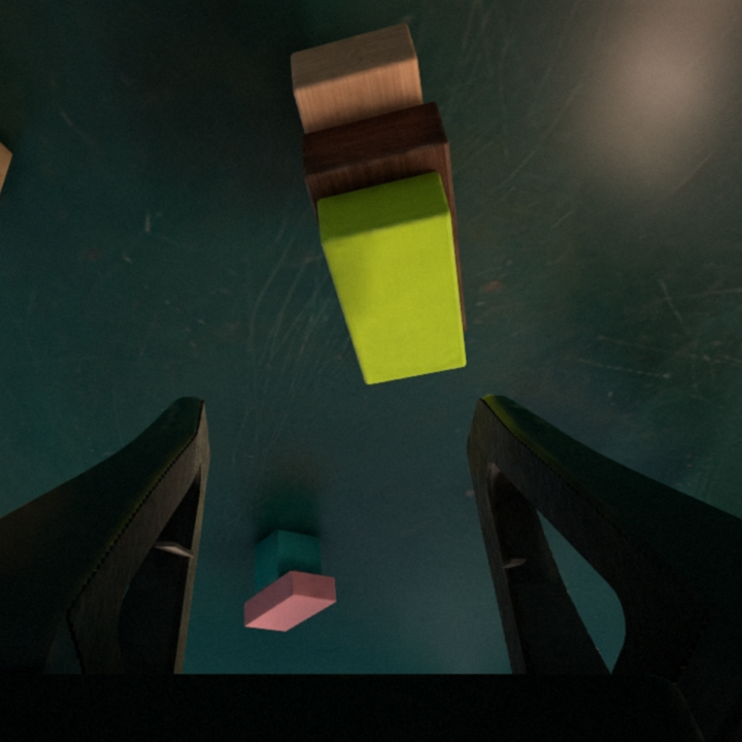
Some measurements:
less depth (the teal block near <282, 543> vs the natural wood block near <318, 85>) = The natural wood block
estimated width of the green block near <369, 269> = 24 millimetres
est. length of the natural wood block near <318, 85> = 24 millimetres
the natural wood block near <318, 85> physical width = 17 millimetres
